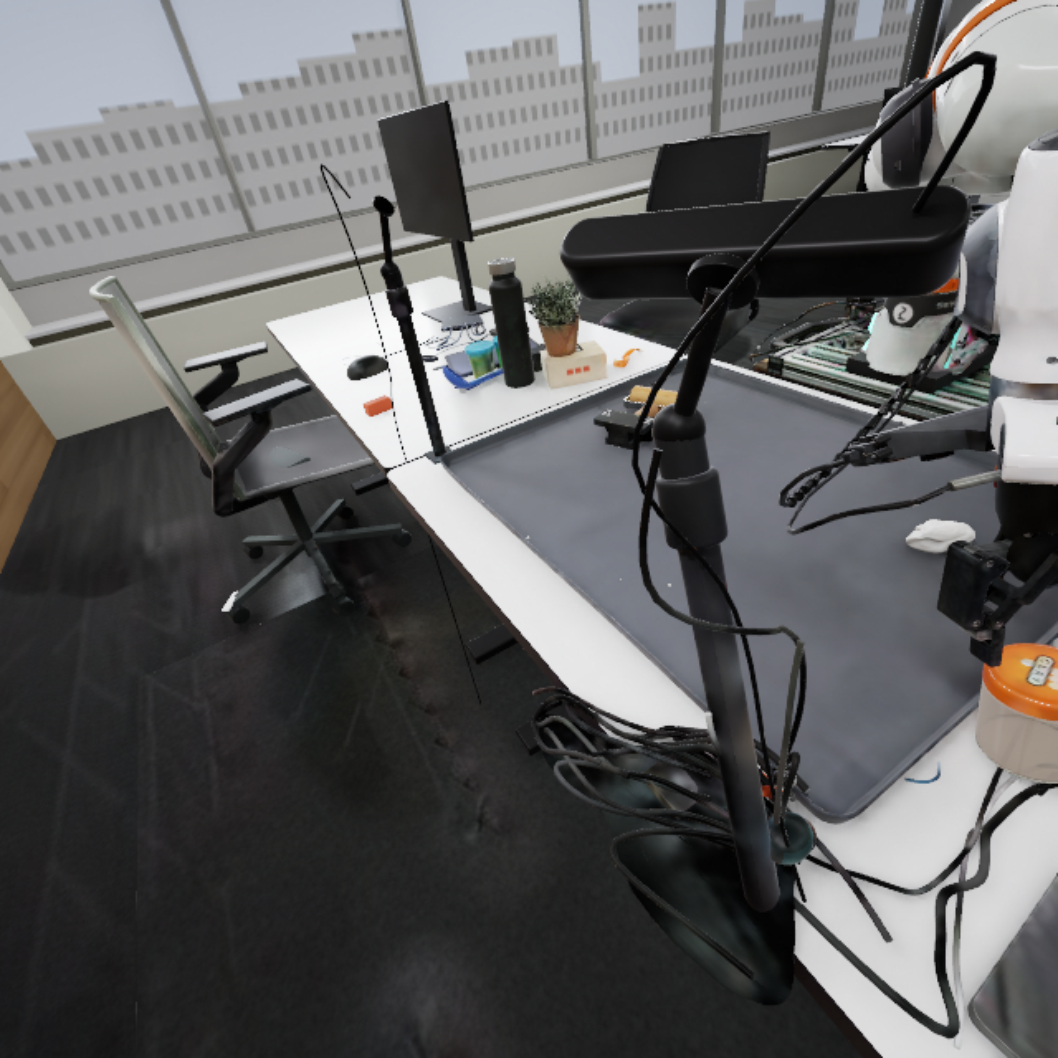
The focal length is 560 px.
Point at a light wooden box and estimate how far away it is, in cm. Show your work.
Pixel: (586, 369)
Edge pixels: (542, 371), (606, 358)
Size in the image = sqrt((606 - 542)^2 + (371 - 358)^2) = 65 px
Actual size ≈ 14.6 cm
Depth = focal length * actual size / size in the image = 560 * 14.6 / 65 = 125.8 cm
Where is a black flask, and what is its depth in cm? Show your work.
Pixel: (503, 311)
Edge pixels: (503, 274), (520, 388)
Size in the image = sqrt((520 - 503)^2 + (388 - 274)^2) = 115 px
Actual size ≈ 24.2 cm
Depth = focal length * actual size / size in the image = 560 * 24.2 / 115 = 117.8 cm
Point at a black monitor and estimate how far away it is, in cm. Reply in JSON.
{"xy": [442, 210], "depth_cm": 165.9}
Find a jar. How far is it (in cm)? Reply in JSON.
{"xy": [1017, 744], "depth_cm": 44.0}
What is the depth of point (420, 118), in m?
1.542
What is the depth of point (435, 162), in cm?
157.3
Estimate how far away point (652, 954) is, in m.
1.017
